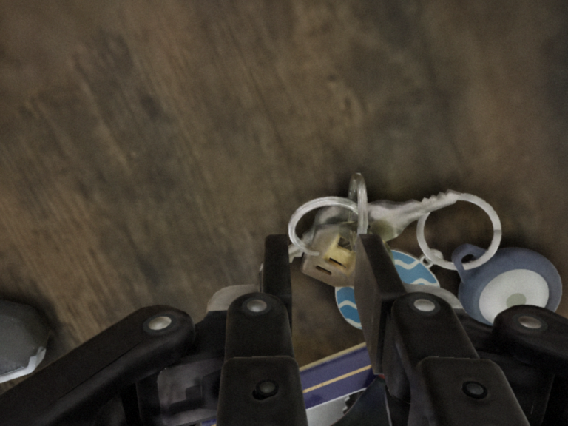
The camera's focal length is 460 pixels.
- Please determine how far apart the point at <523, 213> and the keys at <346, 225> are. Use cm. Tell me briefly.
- 6.7 centimetres or so.
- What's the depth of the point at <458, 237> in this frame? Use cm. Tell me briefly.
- About 18.2 centimetres from the camera.
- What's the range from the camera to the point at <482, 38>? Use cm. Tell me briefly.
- I'd estimate 15.6 centimetres.
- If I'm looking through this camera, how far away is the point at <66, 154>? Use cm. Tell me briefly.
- Roughly 18.5 centimetres from the viewpoint.
